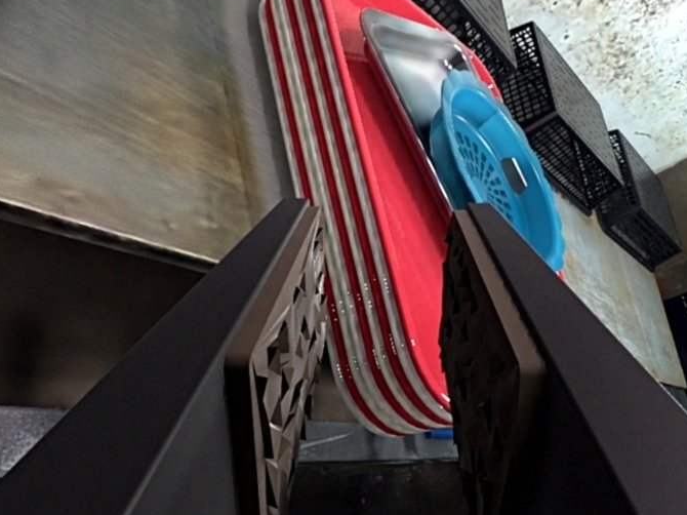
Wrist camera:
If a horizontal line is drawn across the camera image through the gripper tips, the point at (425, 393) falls below it.
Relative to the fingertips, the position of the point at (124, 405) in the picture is lower.
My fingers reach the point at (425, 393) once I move 2.7 cm right, 17.1 cm down and 20.7 cm forward.
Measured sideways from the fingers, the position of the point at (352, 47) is 3.3 cm left.
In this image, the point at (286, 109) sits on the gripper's left.
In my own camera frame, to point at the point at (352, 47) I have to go up.
